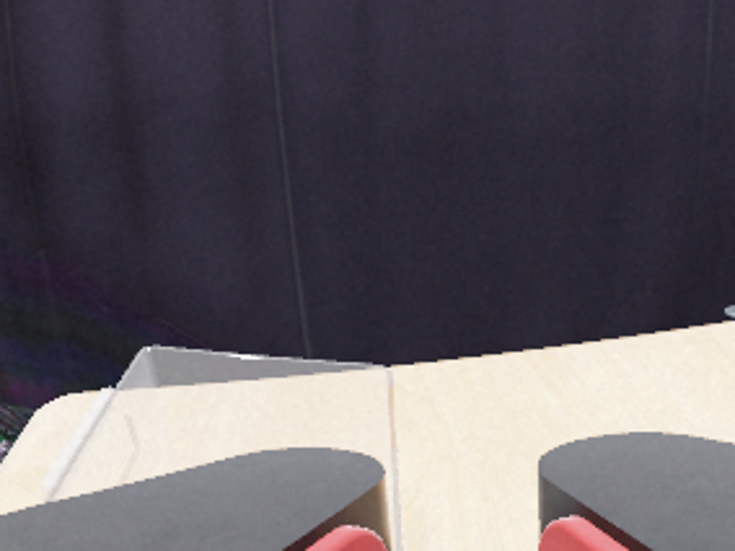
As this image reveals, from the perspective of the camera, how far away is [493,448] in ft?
1.126

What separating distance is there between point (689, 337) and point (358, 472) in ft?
1.360

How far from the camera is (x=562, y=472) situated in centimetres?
7.5

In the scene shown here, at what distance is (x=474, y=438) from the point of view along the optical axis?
35.4 centimetres

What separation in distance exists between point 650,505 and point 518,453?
28.7cm

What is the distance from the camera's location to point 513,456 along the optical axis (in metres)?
0.334

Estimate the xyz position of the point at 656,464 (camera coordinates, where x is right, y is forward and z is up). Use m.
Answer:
(0.034, 0.073, -0.023)

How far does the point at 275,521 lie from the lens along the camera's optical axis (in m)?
0.067

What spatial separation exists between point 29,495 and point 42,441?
5.7 centimetres

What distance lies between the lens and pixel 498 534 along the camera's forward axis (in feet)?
0.922

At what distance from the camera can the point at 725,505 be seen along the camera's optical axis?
2.27 inches

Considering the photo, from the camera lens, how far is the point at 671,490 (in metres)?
0.064

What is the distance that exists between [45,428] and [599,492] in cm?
41.2

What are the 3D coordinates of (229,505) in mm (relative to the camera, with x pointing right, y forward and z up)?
(-16, 72, -26)

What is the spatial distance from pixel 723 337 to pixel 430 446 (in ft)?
0.757

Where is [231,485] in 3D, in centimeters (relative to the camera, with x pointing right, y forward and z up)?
(-1.7, 7.9, -2.6)

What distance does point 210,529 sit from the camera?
0.066 metres
